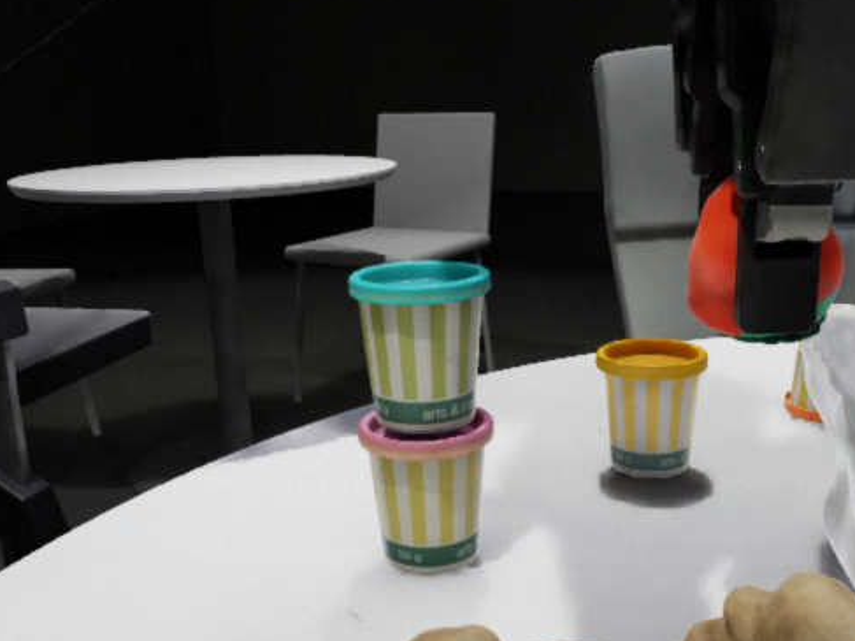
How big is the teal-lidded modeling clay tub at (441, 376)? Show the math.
True size ≈ 3.9 cm
Opposite edges: (368, 368), (477, 363)
Apparent size = √((477 - 368)² + (368 - 363)²) = 109 px
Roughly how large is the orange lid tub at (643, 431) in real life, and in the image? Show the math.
True size ≈ 3.9 cm
Opposite edges: (607, 424), (693, 426)
Apparent size = √((693 - 607)² + (426 - 424)²) = 86 px
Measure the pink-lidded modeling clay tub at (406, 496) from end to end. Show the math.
True size ≈ 3.9 cm
Opposite edges: (377, 515), (480, 509)
Apparent size = √((480 - 377)² + (515 - 509)²) = 103 px
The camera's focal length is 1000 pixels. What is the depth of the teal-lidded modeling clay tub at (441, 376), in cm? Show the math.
Depth = focal length · true size / apparent size = 1000 · 3.9 / 109 = 35.8 cm
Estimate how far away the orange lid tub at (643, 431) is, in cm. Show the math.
Depth = focal length · true size / apparent size = 1000 · 3.9 / 86 = 45.3 cm
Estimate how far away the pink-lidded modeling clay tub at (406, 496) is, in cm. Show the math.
Depth = focal length · true size / apparent size = 1000 · 3.9 / 103 = 37.9 cm
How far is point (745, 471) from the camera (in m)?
0.466
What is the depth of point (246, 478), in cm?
47.4
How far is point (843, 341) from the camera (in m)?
0.375
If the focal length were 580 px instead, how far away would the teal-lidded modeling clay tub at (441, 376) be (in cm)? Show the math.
Depth = focal length · true size / apparent size = 580 · 3.9 / 109 = 20.8 cm
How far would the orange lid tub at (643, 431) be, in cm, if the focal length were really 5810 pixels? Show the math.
Depth = focal length · true size / apparent size = 5810 · 3.9 / 86 = 263.5 cm
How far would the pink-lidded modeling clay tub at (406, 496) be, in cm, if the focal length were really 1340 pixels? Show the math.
Depth = focal length · true size / apparent size = 1340 · 3.9 / 103 = 50.7 cm
